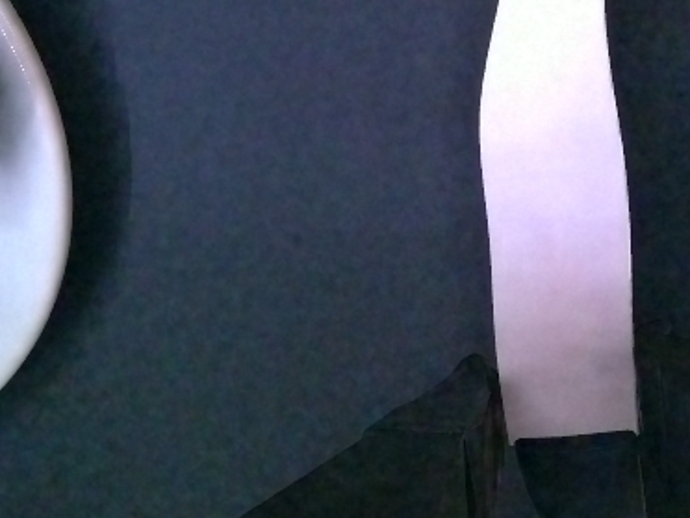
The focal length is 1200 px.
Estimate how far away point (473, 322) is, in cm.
17.5
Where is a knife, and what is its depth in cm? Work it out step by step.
Location: (535, 45)
Opposite edges: (484, 196), (626, 186)
Span in the image = √((626 − 484)² + (196 − 186)²) = 142 px
Physical span ≈ 1.6 cm
Distance = focal length × physical span / span in the image = 1200 × 1.6 / 142 = 13.5 cm
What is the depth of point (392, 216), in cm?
16.6
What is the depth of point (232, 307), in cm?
17.1
